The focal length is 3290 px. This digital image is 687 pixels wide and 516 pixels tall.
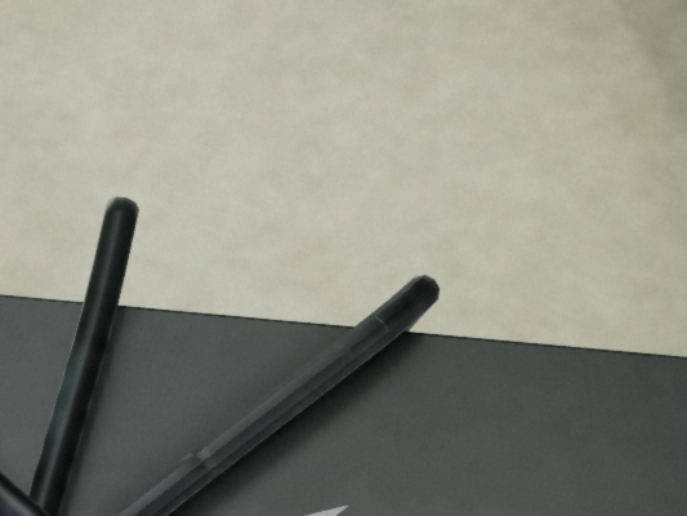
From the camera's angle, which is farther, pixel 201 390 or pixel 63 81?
pixel 63 81

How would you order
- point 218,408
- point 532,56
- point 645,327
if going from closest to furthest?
point 218,408 → point 645,327 → point 532,56

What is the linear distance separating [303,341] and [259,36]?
139.0 centimetres

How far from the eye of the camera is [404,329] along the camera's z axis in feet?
1.865

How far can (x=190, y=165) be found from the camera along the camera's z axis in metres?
1.889

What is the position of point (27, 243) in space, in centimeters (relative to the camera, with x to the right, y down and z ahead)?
(-17.8, -0.8, 185.1)

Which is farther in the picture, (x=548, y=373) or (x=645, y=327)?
(x=645, y=327)

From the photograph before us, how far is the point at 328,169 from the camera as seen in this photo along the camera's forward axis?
1889 mm

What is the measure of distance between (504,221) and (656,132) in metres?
0.113

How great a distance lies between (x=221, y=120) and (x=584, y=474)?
136.5cm

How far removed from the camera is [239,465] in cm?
55.5

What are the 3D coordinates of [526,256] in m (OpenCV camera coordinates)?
(0.103, -0.001, 1.852)

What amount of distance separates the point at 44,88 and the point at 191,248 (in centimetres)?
14.9

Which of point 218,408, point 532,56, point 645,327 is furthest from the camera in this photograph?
point 532,56

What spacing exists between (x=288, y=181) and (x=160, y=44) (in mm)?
130

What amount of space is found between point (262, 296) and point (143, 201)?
0.096 m

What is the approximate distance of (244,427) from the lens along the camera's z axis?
54.9 centimetres

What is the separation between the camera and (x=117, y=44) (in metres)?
1.947

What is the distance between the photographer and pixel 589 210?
1874 mm

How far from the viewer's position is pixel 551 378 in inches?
22.36

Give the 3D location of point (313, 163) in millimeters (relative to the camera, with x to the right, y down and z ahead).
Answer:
(-17, -54, 1892)

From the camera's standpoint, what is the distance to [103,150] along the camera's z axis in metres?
1.895

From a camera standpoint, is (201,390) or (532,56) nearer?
(201,390)
